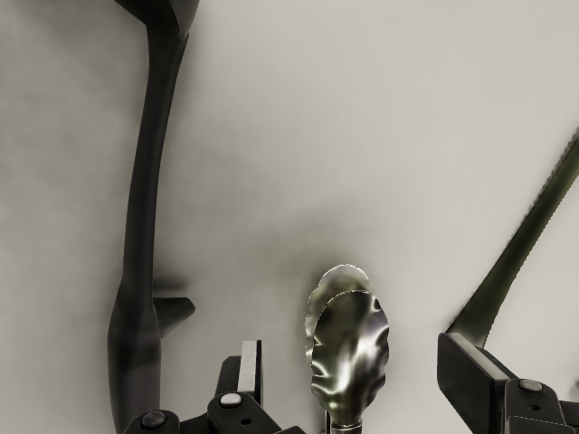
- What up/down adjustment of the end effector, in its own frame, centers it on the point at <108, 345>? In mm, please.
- Down 10 mm.
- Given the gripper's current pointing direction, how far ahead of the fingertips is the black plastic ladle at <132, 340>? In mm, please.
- 19 mm.
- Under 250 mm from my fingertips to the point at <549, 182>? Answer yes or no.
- Yes.
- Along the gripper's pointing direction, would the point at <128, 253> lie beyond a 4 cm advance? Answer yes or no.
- No.
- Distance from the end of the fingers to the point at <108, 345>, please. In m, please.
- 0.111 m.
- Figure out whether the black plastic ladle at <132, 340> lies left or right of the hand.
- Left.
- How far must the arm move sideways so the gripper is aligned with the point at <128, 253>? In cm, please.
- Left 8.7 cm.
